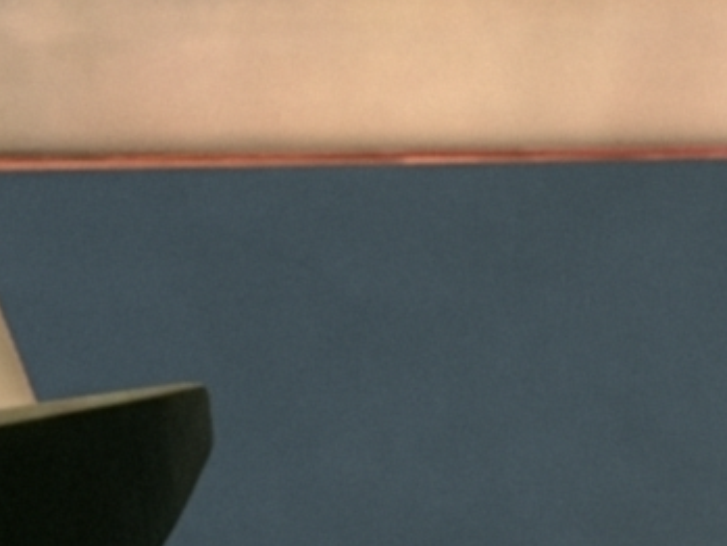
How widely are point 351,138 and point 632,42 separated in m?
0.080

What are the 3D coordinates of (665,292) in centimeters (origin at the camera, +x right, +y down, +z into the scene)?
(9.9, 0.6, 17.4)

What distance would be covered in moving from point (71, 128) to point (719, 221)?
18.6 centimetres

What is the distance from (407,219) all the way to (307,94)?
4.3 cm

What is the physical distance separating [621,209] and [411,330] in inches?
2.92

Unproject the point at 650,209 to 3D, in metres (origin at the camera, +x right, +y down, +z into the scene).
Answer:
(0.087, -0.019, 0.161)

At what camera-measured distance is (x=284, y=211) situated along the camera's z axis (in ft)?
0.540

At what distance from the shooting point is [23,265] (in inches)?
6.89

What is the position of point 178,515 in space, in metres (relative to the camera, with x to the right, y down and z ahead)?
(-0.022, 0.031, 0.076)

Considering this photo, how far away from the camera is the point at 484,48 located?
0.149m

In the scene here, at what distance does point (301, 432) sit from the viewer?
0.666ft

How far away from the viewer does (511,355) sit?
18.7 cm

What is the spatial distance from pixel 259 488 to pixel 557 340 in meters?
0.120

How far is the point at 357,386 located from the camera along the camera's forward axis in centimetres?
19.4

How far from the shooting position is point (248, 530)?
8.88 inches

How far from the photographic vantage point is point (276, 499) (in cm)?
21.8

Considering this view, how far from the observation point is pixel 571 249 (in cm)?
16.8
